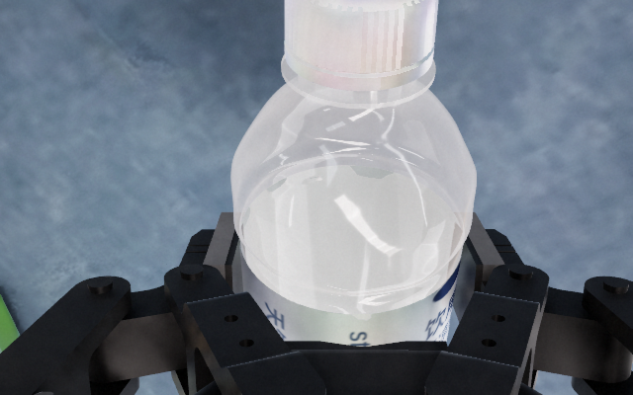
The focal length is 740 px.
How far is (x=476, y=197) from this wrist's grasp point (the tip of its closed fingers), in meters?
0.18

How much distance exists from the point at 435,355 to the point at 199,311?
43 mm

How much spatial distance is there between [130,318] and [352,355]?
1.94 inches

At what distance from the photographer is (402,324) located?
169mm

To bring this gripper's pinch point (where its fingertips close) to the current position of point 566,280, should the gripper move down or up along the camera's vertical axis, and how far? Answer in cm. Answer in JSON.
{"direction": "down", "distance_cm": 2.9}

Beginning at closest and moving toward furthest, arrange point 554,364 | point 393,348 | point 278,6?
point 393,348, point 554,364, point 278,6

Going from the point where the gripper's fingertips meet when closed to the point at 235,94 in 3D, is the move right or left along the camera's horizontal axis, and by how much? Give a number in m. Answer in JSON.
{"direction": "left", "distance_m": 0.046}

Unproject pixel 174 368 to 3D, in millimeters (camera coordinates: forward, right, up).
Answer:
(158, -30, -37)

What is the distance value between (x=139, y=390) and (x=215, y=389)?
323 mm

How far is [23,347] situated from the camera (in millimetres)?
131

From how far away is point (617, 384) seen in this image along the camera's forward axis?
15.4 cm

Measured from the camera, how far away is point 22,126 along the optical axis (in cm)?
34.9

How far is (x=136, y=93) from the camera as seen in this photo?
0.34 m

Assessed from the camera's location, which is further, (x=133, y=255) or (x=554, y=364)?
(x=133, y=255)

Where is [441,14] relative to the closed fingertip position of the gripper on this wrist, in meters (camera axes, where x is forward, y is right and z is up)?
(0.120, 0.046, 0.094)

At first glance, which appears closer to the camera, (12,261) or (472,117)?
(472,117)

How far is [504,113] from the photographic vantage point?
1.121 feet

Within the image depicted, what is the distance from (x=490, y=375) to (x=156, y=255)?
292 mm

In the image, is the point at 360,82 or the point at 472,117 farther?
the point at 472,117

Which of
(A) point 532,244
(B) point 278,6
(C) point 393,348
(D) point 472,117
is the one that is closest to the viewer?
(C) point 393,348

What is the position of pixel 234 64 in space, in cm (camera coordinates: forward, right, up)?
(33.3, -3.7, 6.0)

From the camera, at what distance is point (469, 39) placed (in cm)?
32.6

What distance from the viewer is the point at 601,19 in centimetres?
32.1

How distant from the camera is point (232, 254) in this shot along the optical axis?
0.17 metres

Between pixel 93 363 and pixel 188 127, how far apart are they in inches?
8.16

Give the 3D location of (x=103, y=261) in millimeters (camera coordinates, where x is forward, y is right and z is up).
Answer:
(382, -111, -33)
